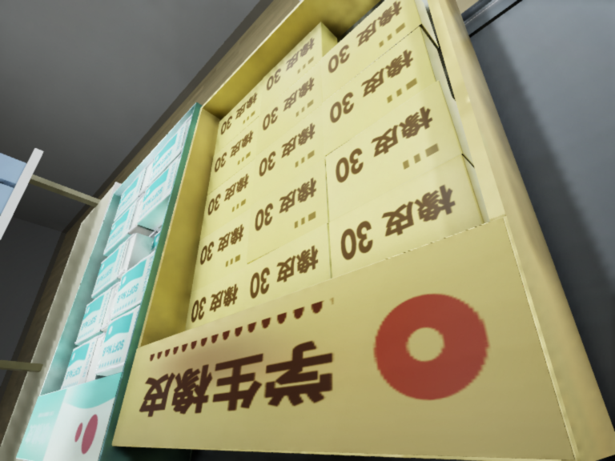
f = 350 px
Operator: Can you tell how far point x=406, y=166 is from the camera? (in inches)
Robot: Its depth is about 3.3 inches.
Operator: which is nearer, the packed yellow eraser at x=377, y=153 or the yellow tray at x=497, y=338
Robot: Pretty sure it's the yellow tray.
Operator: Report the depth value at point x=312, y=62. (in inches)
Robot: Its depth is about 5.4 inches.
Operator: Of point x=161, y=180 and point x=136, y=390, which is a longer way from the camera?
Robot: The more distant is point x=161, y=180.
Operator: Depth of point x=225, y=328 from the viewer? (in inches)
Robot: Point x=225, y=328 sits about 3.5 inches away.
